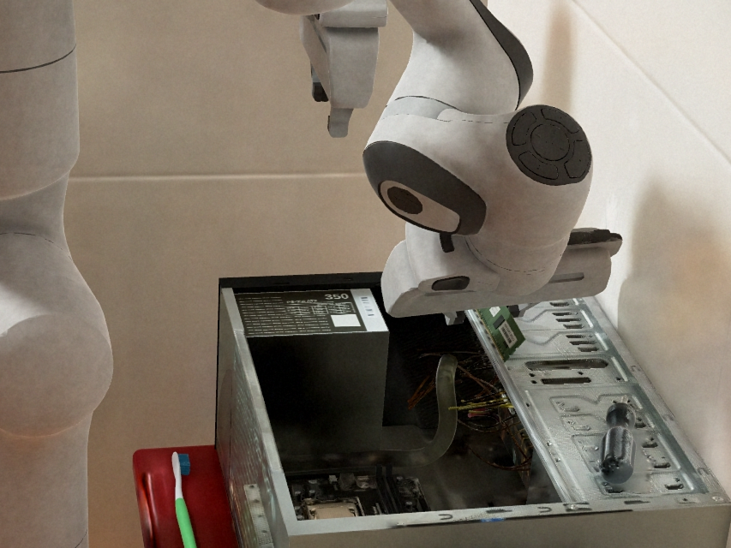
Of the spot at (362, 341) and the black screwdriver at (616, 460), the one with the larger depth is the spot at (362, 341).
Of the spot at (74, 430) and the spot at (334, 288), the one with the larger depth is the spot at (334, 288).
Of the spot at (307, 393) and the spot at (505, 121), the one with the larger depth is the spot at (307, 393).
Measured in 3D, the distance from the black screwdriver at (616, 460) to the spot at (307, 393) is 0.34 meters.
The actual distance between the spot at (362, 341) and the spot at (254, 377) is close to 0.15 meters.
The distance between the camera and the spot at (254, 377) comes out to 1.44 meters.
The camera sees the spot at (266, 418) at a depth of 1.38 meters.
